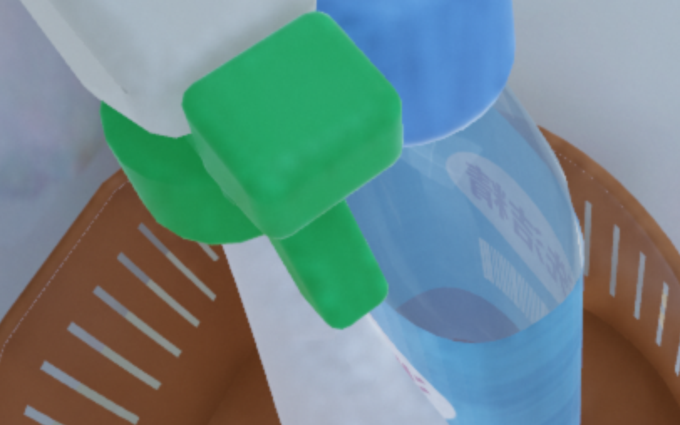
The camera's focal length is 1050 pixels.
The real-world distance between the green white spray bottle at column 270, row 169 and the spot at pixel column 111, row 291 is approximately 227 mm.
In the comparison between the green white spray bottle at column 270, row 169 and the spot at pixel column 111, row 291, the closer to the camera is the green white spray bottle at column 270, row 169.
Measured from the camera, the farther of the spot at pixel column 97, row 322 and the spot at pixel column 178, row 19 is the spot at pixel column 97, row 322.
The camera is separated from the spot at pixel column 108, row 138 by 150 mm.
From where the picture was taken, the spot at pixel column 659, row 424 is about 333 mm away.
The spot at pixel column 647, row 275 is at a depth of 292 mm.
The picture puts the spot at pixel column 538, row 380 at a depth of 234 mm.
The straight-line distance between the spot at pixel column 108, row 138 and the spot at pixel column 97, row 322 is 177 mm.
